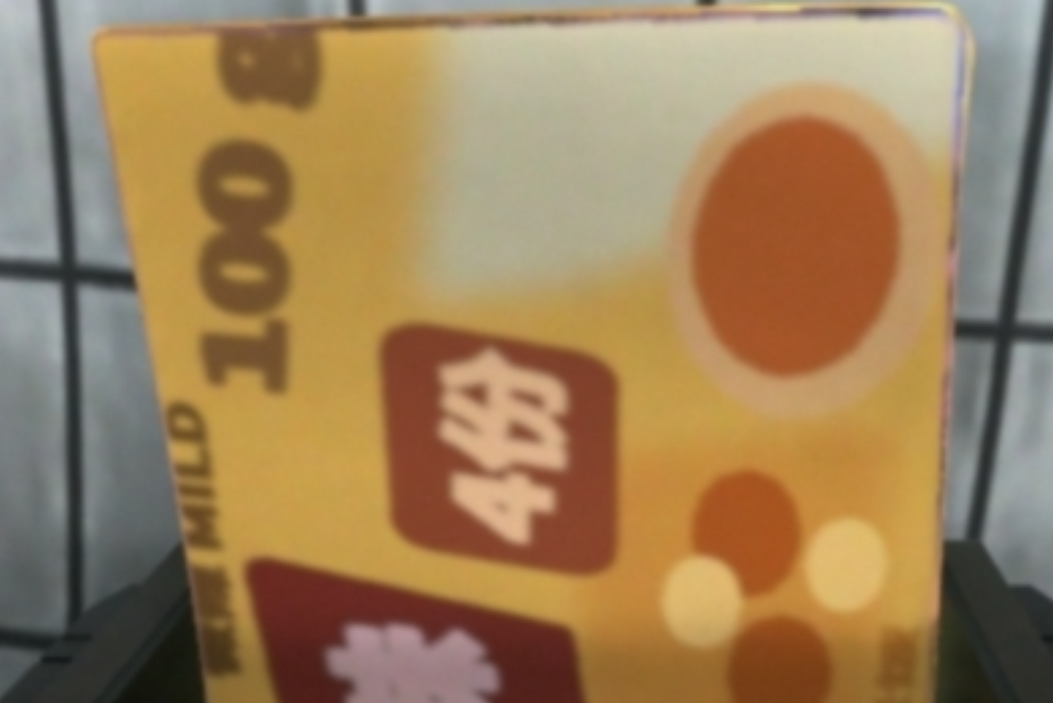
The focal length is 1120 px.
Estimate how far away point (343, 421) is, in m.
0.100
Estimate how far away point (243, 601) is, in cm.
10.6
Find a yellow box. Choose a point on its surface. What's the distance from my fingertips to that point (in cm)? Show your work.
Where the fingertips would meet: pixel (585, 609), depth: about 12.9 cm
Yellow box: pixel (626, 655), depth: about 10.6 cm
Ahead = object depth - fingertip depth = 10.6 - 12.9 = -2.3 cm
Right of the fingertips: about 0.5 cm
Down from the fingertips: about -0.1 cm
Total distance = sqrt(ahead^2 + right^2 + down^2) = sqrt((-2.3)^2 + 0.5^2 + (-0.1)^2) = 2.4 cm
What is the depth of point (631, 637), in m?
0.106
